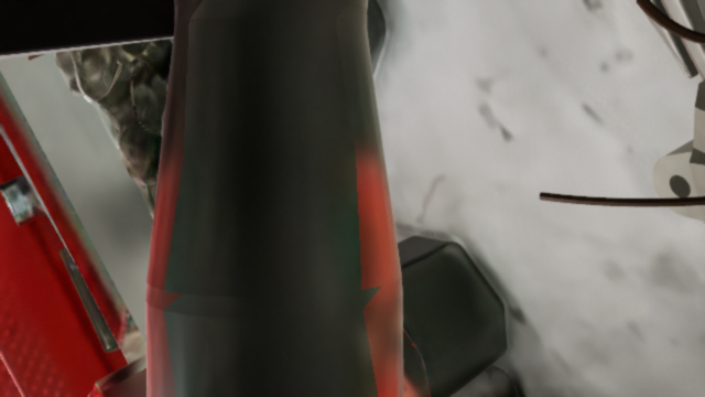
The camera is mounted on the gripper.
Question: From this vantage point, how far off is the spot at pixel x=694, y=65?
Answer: It's 21.5 cm away.

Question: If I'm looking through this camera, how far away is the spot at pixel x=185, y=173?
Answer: It's roughly 8.5 cm from the lens.

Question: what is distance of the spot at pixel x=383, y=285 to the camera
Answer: Roughly 8.8 cm.

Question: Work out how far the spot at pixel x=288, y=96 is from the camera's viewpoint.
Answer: It's roughly 8.3 cm from the lens.

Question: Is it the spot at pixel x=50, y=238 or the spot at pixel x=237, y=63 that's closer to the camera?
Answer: The spot at pixel x=237, y=63 is the nearer one.

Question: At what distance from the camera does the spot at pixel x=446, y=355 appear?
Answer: Somewhere near 35.6 cm.

